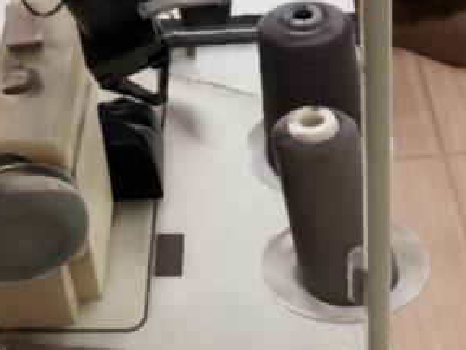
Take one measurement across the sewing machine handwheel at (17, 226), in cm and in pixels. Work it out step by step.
Physical size ≈ 11.1 cm
Endpoints: (0, 283), (38, 162)
Size in pixels = √((38 - 0)² + (283 - 162)²) = 127 px
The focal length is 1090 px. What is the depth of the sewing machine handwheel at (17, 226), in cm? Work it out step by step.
Depth = focal length · physical size / size in pixels = 1090 · 11.1 / 127 = 95.3 cm
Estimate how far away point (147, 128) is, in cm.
116.5
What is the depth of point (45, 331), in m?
1.06
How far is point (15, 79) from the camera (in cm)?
97.8
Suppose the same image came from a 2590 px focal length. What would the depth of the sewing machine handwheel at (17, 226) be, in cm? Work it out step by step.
Depth = focal length · physical size / size in pixels = 2590 · 11.1 / 127 = 226.4 cm
